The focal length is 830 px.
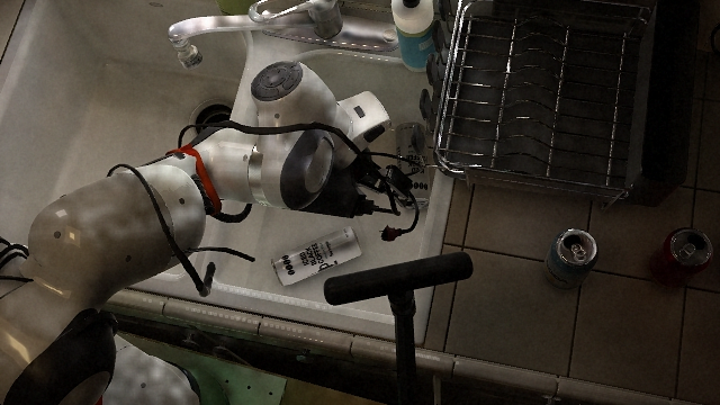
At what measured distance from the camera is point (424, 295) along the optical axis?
1.271 meters

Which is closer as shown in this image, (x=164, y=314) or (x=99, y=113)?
(x=164, y=314)

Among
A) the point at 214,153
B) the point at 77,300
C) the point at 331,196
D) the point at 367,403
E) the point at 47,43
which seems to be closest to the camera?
the point at 77,300

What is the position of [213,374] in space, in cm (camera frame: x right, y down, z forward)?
(-25.4, 29.7, 144.1)

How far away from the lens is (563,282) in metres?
1.213

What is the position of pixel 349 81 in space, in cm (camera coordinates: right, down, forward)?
(-1.9, -21.7, 149.5)

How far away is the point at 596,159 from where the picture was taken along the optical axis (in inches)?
51.22

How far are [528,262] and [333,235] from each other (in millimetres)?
362

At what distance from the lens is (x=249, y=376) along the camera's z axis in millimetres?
1434

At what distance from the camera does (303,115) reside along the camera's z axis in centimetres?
102.1

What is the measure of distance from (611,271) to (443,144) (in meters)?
0.321

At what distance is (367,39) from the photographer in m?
1.415

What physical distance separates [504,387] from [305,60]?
2.086 feet

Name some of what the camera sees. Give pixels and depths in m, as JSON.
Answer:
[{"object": "dish rack cutlery holder", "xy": [658, 111], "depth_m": 1.285}, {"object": "blue can", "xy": [570, 246], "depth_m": 1.156}, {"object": "silver can", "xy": [311, 253], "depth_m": 1.455}, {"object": "red can", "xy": [677, 251], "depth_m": 1.141}]

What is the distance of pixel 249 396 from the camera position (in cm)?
142.3

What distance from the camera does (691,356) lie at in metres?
1.207

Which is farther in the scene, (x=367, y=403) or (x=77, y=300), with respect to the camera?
(x=367, y=403)

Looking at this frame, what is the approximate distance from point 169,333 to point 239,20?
644 mm
